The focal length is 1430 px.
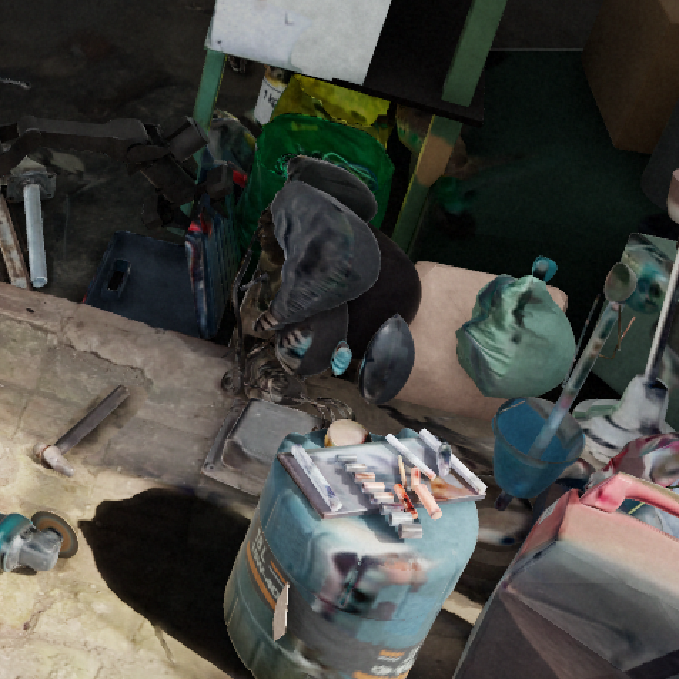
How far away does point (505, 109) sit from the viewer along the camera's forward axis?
2999 millimetres

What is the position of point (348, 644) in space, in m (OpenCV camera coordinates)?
(0.011, 0.425, 2.033)

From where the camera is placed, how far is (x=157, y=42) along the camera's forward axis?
141.15 inches

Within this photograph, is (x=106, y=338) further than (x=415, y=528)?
Yes

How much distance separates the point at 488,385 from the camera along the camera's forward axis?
2580 millimetres

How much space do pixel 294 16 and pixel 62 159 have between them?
73.5 cm

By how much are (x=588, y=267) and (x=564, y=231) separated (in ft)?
0.292

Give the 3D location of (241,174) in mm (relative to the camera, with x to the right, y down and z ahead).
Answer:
(-189, -318, 2749)

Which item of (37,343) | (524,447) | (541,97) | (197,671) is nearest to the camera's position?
(197,671)

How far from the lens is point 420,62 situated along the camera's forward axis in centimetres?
285.2

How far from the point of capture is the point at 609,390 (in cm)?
299.8

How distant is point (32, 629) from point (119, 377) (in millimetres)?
569

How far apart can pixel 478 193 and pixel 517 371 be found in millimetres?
430

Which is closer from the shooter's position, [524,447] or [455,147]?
[524,447]

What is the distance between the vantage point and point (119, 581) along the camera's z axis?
2274 mm

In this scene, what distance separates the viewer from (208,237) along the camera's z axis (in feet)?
8.501

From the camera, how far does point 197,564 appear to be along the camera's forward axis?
2334 mm

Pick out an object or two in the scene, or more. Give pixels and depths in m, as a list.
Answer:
- blue plastic container (355, 609): 1.990 m
